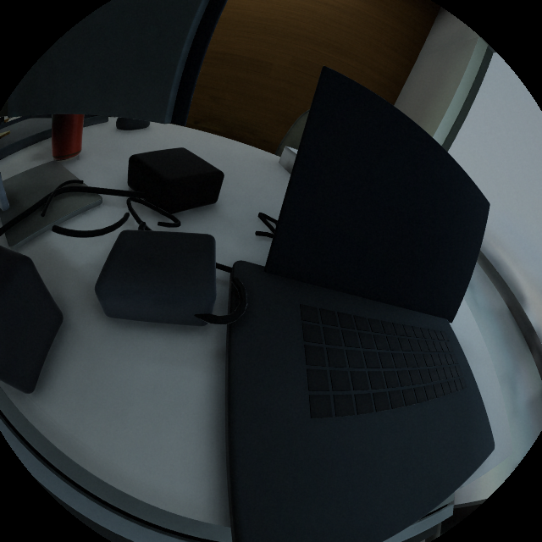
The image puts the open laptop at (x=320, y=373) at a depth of 13.5 cm.
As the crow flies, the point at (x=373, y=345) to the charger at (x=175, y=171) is 26.9 cm.
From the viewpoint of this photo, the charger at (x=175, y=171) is 20.8 cm away.
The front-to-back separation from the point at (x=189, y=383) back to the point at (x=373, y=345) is 5.6 cm.
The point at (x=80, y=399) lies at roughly 7.6 cm from the camera.
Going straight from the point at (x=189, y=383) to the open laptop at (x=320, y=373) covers 8.7 cm.
